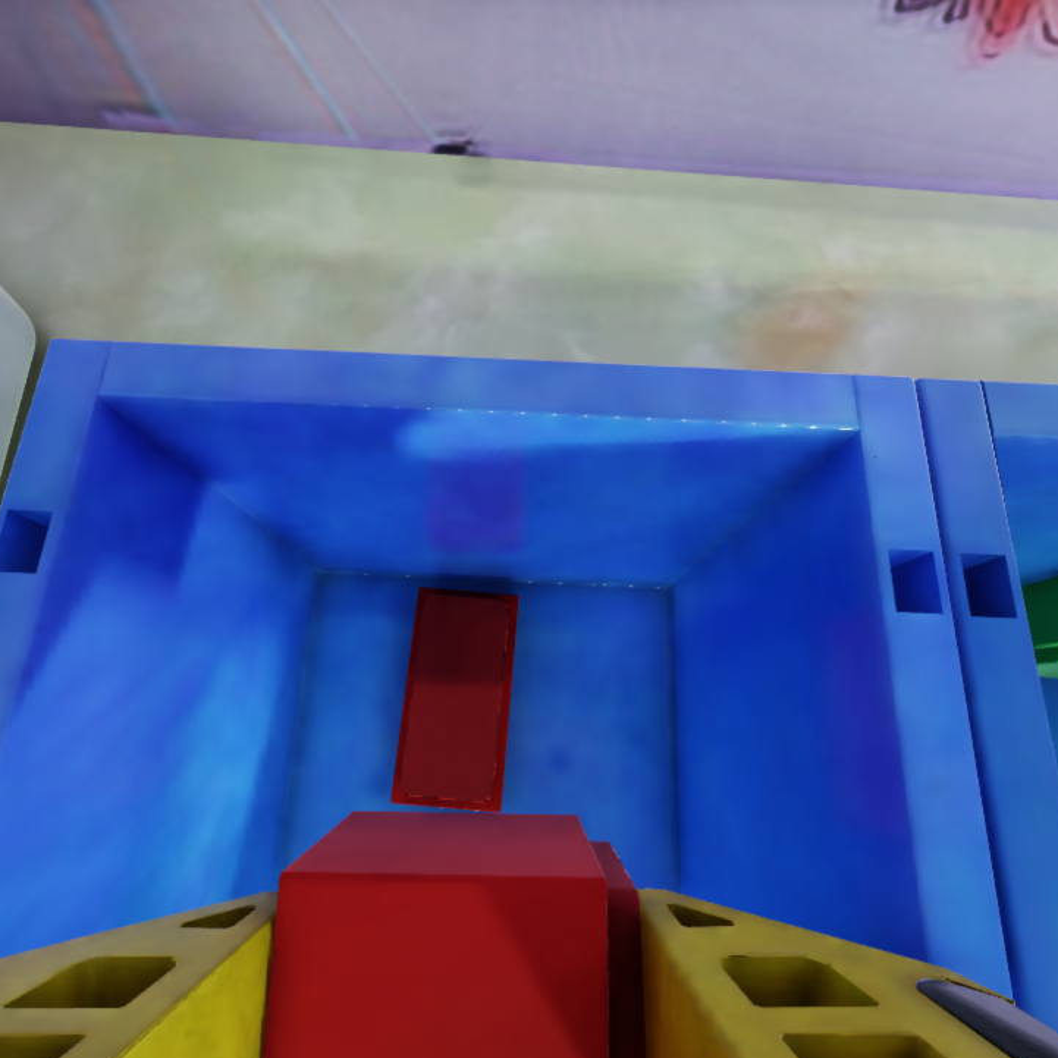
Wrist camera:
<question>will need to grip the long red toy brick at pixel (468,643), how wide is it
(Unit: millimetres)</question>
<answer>32</answer>
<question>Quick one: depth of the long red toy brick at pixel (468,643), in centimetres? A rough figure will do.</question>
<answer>17</answer>
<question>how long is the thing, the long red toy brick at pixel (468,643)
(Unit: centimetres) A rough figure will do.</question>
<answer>6</answer>
